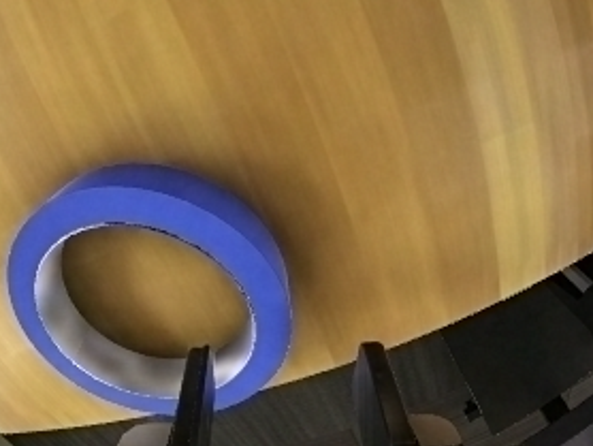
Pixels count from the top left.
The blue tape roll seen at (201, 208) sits 11 centimetres from the camera.
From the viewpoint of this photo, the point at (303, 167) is 13 centimetres away.
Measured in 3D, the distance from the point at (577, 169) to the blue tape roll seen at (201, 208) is 15 centimetres.
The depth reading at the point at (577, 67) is 12 centimetres.
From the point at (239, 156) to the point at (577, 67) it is 13 centimetres.
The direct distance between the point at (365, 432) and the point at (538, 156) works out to 12 centimetres.
